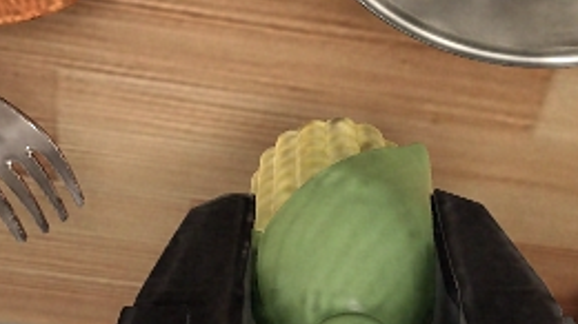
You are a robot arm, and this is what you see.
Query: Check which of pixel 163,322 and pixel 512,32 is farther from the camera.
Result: pixel 512,32
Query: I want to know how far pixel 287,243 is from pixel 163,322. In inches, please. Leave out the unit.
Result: 1.0
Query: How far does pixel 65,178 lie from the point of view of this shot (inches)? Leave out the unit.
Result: 7.3
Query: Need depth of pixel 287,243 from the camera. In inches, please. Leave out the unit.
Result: 5.2
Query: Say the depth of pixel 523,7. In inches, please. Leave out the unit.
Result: 5.8
